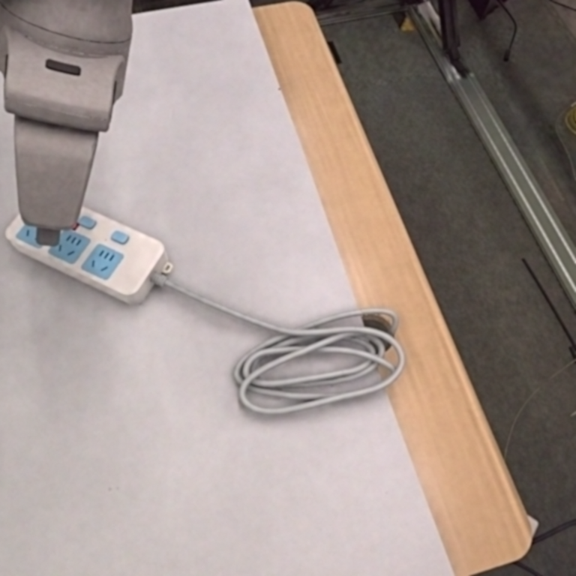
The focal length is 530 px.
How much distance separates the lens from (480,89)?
156.9 cm

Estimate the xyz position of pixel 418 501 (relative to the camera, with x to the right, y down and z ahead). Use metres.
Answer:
(0.123, 0.201, 0.497)

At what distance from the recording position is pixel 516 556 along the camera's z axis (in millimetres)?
496

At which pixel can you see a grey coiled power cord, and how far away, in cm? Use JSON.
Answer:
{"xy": [305, 333], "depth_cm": 54.2}

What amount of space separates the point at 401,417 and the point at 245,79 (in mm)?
485

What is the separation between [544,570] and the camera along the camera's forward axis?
1047 millimetres

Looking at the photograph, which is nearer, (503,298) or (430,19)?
(503,298)

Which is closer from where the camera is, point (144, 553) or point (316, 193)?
point (144, 553)

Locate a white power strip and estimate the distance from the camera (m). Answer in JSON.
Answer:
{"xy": [108, 268], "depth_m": 0.559}

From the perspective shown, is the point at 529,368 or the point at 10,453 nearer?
the point at 10,453

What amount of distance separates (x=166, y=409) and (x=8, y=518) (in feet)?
0.547

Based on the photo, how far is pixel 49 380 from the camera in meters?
0.536

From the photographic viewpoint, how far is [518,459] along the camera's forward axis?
1137mm

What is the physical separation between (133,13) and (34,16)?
1.561 m

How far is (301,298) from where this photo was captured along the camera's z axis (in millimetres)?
583

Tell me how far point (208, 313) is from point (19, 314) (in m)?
0.201

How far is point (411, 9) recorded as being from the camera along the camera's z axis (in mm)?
1711

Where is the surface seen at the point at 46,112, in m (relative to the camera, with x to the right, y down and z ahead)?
(-0.153, -0.111, 0.333)

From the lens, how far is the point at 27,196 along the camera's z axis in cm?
35.5
